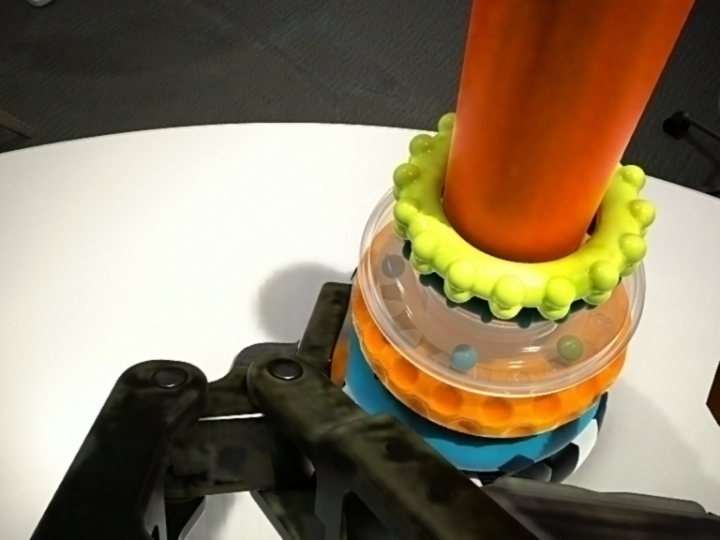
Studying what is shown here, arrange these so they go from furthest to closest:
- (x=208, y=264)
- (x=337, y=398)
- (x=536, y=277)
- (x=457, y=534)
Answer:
(x=208, y=264), (x=536, y=277), (x=337, y=398), (x=457, y=534)

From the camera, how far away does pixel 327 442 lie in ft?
0.309

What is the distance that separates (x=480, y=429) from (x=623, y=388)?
10.8 cm

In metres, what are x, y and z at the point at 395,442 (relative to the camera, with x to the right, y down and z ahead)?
(0.005, 0.024, 0.092)

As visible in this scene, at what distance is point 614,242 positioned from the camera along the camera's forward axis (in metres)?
0.166

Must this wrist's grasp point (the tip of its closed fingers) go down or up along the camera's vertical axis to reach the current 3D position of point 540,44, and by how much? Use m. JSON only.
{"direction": "up", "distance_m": 0.052}

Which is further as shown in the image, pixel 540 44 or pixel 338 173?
pixel 338 173

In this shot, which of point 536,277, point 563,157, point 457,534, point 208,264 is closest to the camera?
point 457,534

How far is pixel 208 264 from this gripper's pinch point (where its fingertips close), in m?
0.173

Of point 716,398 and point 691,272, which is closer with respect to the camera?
point 716,398

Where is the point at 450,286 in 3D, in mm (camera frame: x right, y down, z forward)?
(22, 4, 165)

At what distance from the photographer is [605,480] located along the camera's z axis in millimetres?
250

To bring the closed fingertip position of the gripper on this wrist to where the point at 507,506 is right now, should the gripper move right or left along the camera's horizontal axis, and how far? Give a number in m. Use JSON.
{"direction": "left", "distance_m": 0.021}

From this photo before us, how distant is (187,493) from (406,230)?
87 mm

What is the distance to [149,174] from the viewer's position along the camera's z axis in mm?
335

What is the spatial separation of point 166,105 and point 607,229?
6.408ft

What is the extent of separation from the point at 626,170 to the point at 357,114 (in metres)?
1.834

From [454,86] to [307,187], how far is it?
71.63 inches

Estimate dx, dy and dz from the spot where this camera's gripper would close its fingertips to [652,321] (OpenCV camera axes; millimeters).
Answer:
(86, 11, 123)

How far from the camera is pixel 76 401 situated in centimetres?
26.1

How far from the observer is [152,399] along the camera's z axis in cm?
10.4

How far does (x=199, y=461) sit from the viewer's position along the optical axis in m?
0.112

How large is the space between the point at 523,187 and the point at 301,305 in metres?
0.159

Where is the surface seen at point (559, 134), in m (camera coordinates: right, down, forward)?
(0.040, -0.027, 0.134)

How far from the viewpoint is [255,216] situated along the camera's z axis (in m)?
0.321

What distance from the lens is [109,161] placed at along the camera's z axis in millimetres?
339

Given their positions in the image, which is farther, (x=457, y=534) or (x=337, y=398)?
(x=337, y=398)
